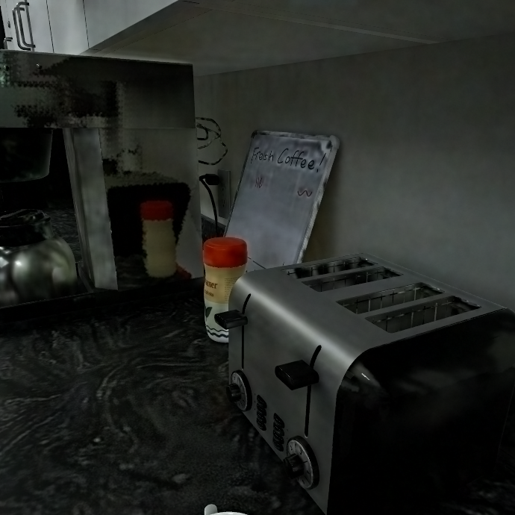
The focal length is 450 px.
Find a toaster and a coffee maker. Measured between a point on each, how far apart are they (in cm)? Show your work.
Toaster: pixel (404, 393), depth ~ 37.1 cm
Coffee maker: pixel (141, 148), depth ~ 79.9 cm
Gap in the image plane ~ 49.2 cm
Depth gap = 79.9 - 37.1 = 42.8 cm
Total distance = sqrt(gap in the image plane**2 + depth gap**2) = sqrt(49.2**2 + 42.8**2) = 65.2 cm
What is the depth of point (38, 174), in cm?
78.1
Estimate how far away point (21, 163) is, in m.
0.746
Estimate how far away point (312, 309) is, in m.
0.451
